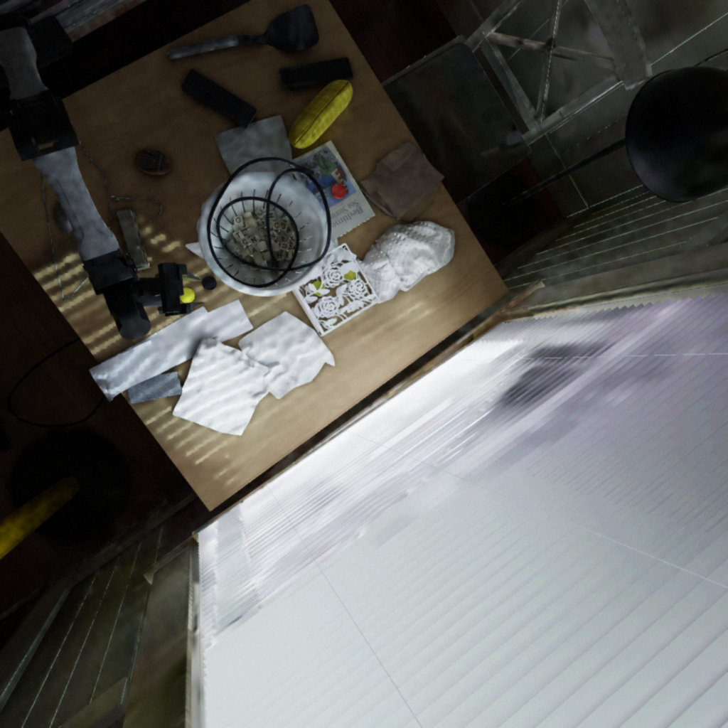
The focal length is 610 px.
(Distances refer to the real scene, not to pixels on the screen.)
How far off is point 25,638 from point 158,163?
45.79 inches

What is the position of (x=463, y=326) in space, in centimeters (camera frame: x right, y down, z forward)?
(30.1, -11.2, 184.8)

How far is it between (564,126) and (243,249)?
1.416 meters

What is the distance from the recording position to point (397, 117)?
149.2 cm

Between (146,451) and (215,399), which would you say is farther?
(146,451)

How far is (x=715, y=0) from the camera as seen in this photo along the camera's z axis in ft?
4.972

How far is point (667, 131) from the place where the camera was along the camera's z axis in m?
1.019

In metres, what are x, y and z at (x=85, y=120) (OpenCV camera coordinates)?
(-0.592, -0.518, 1.306)

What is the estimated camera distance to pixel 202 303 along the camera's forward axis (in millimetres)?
1302

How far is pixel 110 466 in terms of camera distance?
6.419ft

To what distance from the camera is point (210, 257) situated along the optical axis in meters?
1.216

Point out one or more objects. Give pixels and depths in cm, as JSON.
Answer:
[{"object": "yellow post", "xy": [62, 478], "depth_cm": 188.1}, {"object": "floor lamp", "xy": [681, 153], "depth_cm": 101.8}, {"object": "white napkin", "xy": [229, 384], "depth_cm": 136.2}, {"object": "black cable", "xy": [272, 261], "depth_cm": 136.5}, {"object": "black spatula", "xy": [281, 30], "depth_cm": 140.9}]

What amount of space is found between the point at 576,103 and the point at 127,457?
1727mm

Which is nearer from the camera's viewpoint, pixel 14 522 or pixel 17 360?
pixel 14 522

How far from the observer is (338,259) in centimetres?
140.3

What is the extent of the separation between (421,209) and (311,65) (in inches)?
16.34

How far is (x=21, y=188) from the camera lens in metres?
1.271

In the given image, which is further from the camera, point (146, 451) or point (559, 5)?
point (146, 451)
